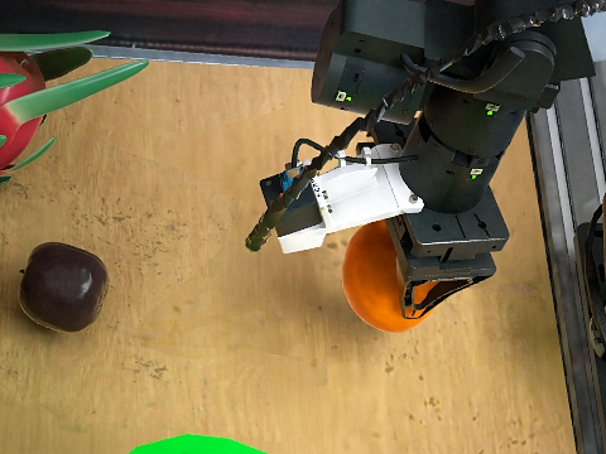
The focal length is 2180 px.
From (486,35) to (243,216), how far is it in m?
0.457

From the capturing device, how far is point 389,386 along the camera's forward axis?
1.456m

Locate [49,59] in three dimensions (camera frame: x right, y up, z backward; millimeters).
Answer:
(-173, 114, -1487)

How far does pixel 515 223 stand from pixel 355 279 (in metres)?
0.204

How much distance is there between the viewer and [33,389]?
1414mm

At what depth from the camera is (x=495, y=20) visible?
3.954ft

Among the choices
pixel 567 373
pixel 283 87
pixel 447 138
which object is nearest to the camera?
pixel 447 138

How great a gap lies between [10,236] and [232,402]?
0.198 m

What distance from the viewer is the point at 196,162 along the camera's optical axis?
155.6cm

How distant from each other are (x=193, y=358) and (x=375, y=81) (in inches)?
11.00

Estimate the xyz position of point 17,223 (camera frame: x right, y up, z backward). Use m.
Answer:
(-0.197, 0.002, -1.497)

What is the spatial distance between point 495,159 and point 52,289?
303 millimetres

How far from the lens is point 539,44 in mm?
1204

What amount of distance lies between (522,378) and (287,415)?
167 mm

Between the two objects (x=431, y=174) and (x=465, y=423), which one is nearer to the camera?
(x=431, y=174)

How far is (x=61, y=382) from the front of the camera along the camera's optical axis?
1.420m

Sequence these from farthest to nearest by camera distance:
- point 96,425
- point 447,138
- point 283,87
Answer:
point 283,87 > point 96,425 > point 447,138

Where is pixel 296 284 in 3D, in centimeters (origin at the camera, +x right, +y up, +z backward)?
(-0.5, -4.0, -149.9)

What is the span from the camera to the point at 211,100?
62.80 inches

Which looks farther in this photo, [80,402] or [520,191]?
[520,191]

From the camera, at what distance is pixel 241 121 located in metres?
1.586

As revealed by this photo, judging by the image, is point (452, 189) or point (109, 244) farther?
point (109, 244)

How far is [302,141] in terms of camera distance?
4.266 feet
